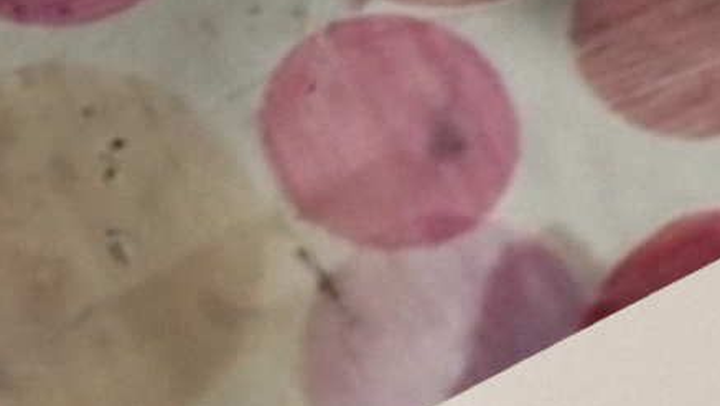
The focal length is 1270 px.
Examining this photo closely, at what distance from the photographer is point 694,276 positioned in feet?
0.706

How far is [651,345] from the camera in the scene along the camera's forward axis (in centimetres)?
21.0

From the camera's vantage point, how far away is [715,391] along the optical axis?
20.9 centimetres

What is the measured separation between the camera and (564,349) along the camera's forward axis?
0.207 meters
